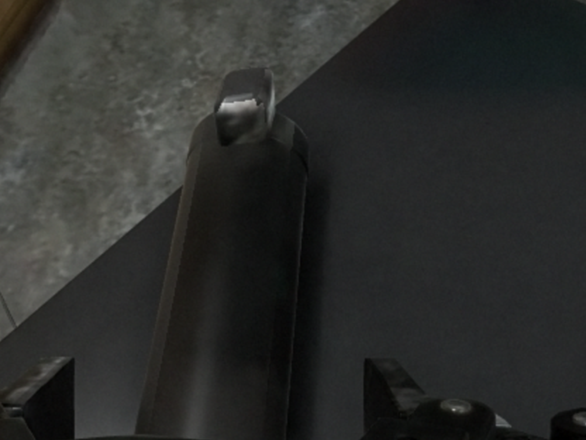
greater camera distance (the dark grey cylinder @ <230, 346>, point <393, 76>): point <393, 76>
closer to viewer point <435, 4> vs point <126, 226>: point <435, 4>
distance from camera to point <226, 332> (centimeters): 18.5
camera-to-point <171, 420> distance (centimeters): 17.3
